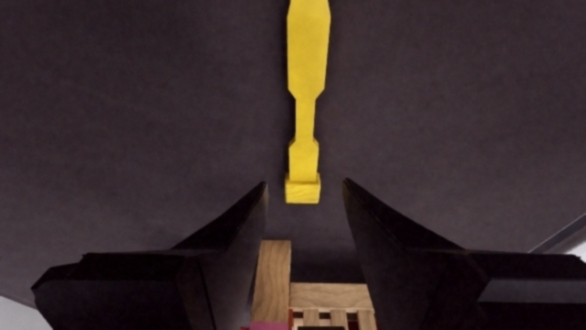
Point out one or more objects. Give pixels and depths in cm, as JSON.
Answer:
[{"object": "long yellow bar", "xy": [307, 55], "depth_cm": 10.5}]

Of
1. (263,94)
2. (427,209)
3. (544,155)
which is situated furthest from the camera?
(427,209)

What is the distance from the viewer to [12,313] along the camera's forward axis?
0.396m

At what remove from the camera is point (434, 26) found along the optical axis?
0.336 feet

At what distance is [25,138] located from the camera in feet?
0.493

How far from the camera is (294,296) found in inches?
7.95

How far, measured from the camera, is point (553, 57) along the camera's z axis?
0.363 ft

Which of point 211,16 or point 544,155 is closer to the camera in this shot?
point 211,16

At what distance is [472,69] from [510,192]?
0.121m

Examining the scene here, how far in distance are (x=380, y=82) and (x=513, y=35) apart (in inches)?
2.28

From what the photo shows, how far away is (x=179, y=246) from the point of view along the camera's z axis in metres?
0.068

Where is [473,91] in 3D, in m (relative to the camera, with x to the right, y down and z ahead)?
(0.095, -0.039, 0.123)

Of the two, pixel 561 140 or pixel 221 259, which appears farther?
pixel 561 140

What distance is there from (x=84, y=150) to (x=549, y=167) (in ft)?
1.038

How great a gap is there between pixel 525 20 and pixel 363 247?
0.393 feet

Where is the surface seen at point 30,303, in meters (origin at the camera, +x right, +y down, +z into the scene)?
(-0.452, 0.239, 0.401)

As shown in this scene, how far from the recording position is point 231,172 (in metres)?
0.169

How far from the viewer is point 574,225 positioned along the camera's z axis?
1.122 ft
